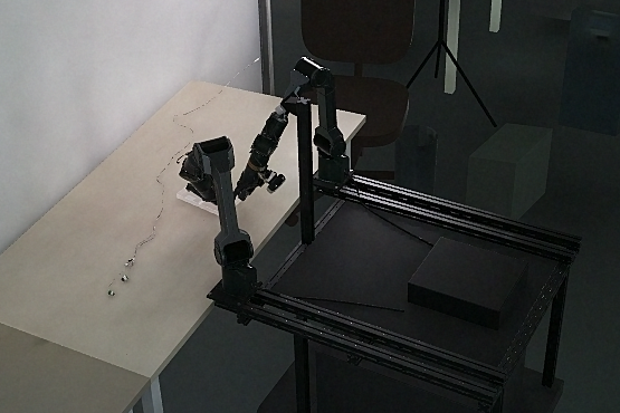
**How wide does the black box at (x=468, y=287) measure in metres? Roughly is fine. Answer in JSON.**
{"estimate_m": 0.3}

